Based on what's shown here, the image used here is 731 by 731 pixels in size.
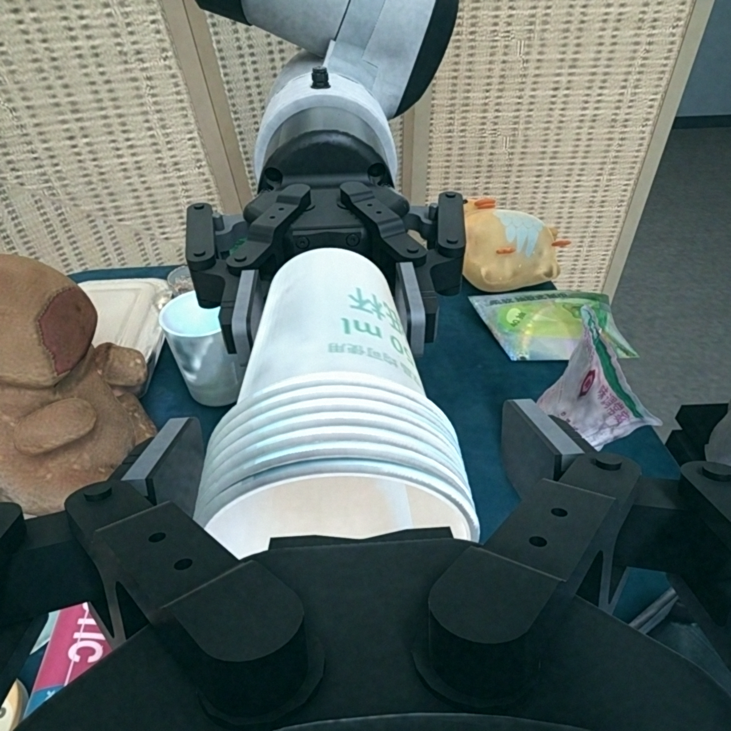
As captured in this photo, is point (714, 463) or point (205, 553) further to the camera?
point (714, 463)

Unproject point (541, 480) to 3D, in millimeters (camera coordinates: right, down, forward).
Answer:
(30, 20, 91)

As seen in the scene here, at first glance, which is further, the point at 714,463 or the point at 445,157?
the point at 445,157

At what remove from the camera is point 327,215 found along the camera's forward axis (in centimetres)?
25.1

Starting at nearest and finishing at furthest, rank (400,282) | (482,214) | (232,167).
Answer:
(400,282), (482,214), (232,167)

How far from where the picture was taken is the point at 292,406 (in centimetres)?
12.4

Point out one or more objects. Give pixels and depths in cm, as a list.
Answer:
- yellow plush toy [508, 246]: 63.8 cm

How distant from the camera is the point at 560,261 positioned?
1.190 m

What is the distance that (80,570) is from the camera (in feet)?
0.326

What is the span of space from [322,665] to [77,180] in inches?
37.15

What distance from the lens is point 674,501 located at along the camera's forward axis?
0.332 ft

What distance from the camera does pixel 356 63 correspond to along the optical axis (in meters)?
0.338

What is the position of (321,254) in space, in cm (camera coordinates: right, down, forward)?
(-1.6, -4.1, 19.7)

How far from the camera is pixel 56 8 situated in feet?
2.280

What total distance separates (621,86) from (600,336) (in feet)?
2.693

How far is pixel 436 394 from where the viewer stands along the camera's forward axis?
55.6 centimetres

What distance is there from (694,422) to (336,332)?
1.544ft

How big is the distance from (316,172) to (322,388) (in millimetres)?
182
